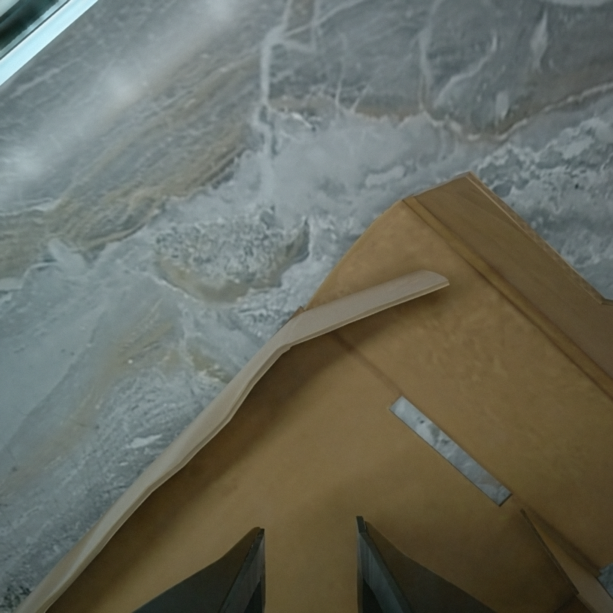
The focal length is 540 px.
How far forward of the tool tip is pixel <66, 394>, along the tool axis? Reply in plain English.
In the pointing direction, the distance still to close between the jaws and pixel <66, 394> is 0.035 metres.
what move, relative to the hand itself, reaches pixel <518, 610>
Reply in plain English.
The move that takes the tool tip to pixel <518, 610>, in its own frame, is 0.082 metres to the right, 0.052 metres down and 0.033 metres forward.
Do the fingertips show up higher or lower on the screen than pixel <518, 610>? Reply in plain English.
In the photo, the fingertips appear higher than pixel <518, 610>.
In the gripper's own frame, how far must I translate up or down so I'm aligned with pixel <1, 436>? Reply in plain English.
In the gripper frame, the vertical correction needed to align with pixel <1, 436> is 0.020 metres up.
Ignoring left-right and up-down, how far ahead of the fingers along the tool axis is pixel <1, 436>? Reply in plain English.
Measured along the approach axis, the fingertips are short of pixel <1, 436> by 0.035 metres.
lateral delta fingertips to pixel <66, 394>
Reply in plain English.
Lining my fingers up with pixel <66, 394> takes a sideways move of 0.088 metres to the left.
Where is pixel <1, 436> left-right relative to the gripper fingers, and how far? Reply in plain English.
To be in line with pixel <1, 436>, the fingertips should slide 0.114 metres to the left.
